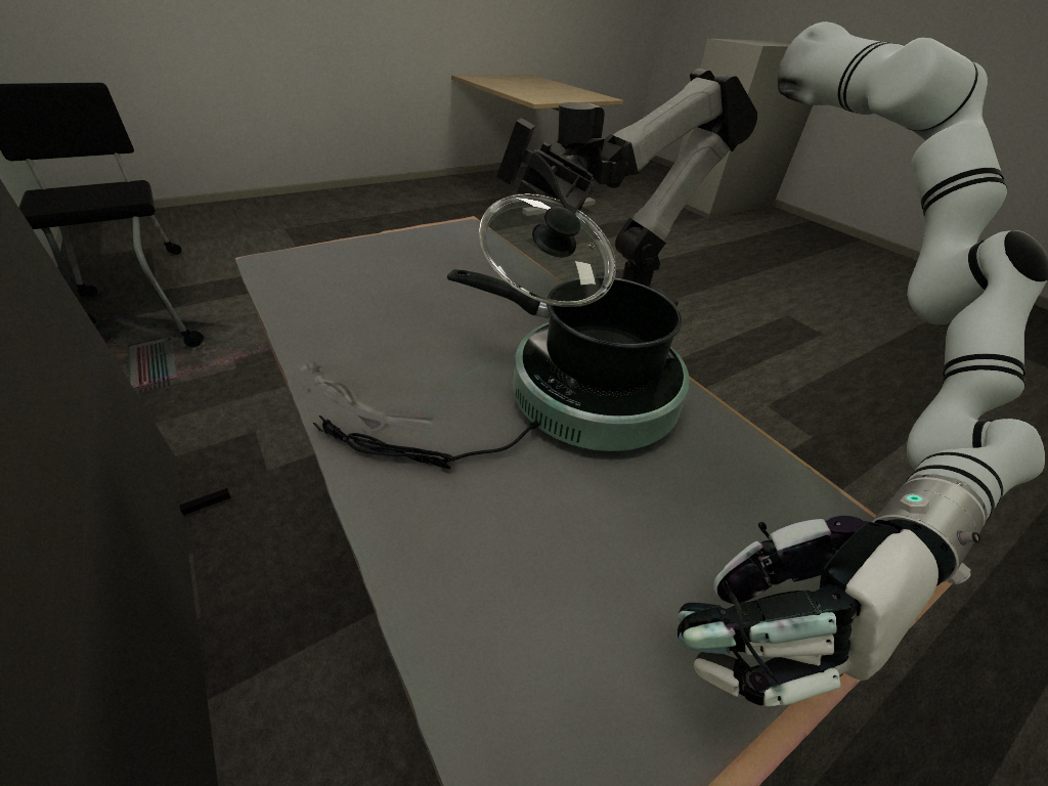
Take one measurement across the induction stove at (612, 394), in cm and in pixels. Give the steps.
Actual size ≈ 23.6 cm
Edge pixels: (513, 375), (681, 408)
Apparent size = √((681 - 513)² + (408 - 375)²) = 171 px
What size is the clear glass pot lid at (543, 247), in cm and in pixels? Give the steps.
Actual size ≈ 19.3 cm
Edge pixels: (482, 217), (612, 282)
Apparent size = √((612 - 482)² + (282 - 217)²) = 145 px
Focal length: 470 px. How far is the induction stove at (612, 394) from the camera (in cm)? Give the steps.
Depth = focal length × actual size / apparent size = 470 × 23.6 / 171 = 64.9 cm
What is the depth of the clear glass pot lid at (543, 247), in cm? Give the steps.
Depth = focal length × actual size / apparent size = 470 × 19.3 / 145 = 62.6 cm
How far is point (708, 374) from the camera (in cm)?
213.6
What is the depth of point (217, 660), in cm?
112.7
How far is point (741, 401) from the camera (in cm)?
200.0
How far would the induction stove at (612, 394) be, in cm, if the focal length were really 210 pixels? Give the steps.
Depth = focal length × actual size / apparent size = 210 × 23.6 / 171 = 29.0 cm
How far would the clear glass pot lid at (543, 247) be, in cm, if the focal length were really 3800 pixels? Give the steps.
Depth = focal length × actual size / apparent size = 3800 × 19.3 / 145 = 505.8 cm
